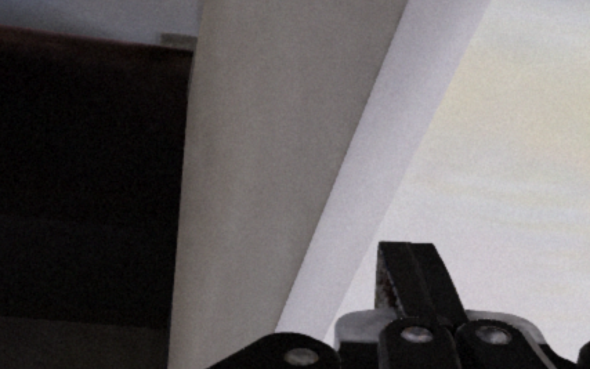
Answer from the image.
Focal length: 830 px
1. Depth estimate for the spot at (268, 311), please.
Approx. 13.1 cm
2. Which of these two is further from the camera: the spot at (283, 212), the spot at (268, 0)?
The spot at (268, 0)
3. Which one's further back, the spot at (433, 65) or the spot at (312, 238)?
The spot at (312, 238)
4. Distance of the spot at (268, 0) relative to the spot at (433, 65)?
Approx. 9.8 cm
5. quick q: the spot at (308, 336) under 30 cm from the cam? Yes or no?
Yes
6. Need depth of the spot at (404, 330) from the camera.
Approx. 12.5 cm
